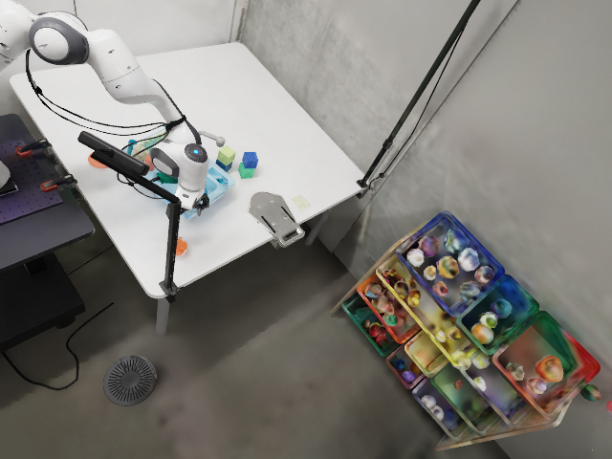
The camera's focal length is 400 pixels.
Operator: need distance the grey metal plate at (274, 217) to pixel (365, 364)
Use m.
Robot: 1.05
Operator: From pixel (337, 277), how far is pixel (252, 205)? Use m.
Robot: 0.96
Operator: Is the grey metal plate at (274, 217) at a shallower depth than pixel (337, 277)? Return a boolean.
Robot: True
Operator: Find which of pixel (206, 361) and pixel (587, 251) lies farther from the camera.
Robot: pixel (206, 361)
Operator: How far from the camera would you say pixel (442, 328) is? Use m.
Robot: 1.87
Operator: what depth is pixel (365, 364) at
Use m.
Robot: 2.20
